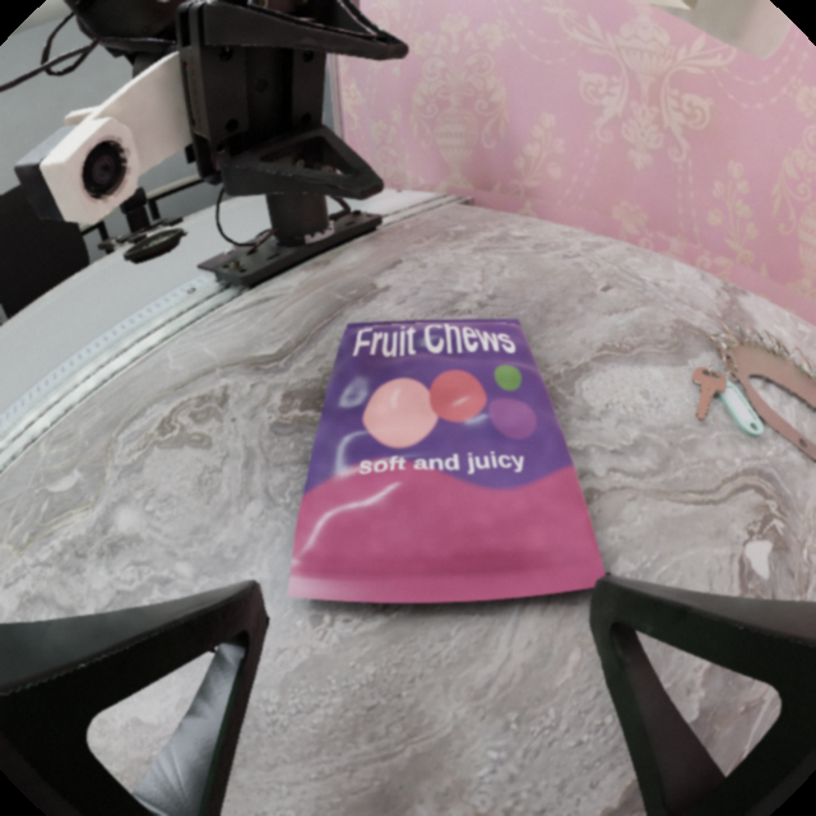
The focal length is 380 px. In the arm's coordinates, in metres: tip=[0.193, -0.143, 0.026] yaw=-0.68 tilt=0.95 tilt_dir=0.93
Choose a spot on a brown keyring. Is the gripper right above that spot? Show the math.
Brown keyring: pixel (780, 374)
Going straight down, the gripper lands at: (427, 638)
Error right in the picture ≈ 0.276 m
Error up in the picture ≈ 0.126 m
Picture right, in the arm's axes = (cos(yaw), sin(yaw)) = (cos(-0.68), sin(-0.68)) = (0.778, -0.629)
Picture up, in the arm's axes = (-sin(yaw), cos(yaw)) = (0.629, 0.778)
Move = error right · picture right + error up · picture up = 0.276 · (0.778, -0.629) + 0.126 · (0.629, 0.778) = (0.294, -0.076) m
New position = tip + move = (0.193, -0.143) + (0.294, -0.076) = (0.487, -0.219) m
Distance to move = √(0.294² + (-0.076)²) = 0.304 m
Lined up (within 0.02 m)? 0.304 ≥ 0.02, so no
